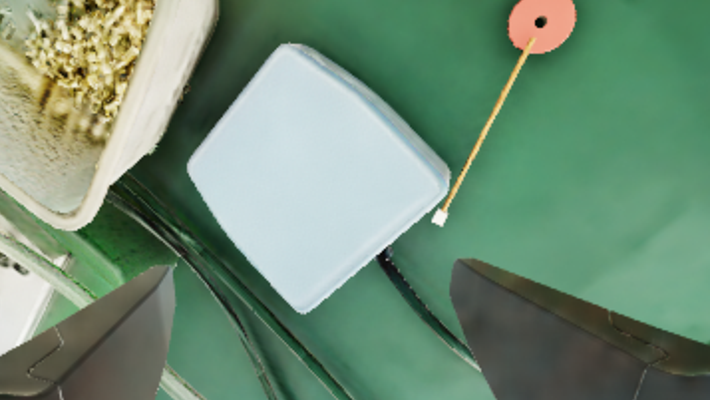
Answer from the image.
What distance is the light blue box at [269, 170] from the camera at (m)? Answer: Roughly 0.184 m.
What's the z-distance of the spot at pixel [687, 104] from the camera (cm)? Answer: Roughly 17.9 cm.
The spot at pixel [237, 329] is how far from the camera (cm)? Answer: Roughly 22.1 cm.
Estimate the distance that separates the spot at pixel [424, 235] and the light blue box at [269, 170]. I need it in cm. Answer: Roughly 7.2 cm.
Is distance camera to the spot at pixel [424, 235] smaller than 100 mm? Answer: No.
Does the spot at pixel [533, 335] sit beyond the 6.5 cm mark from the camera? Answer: Yes.
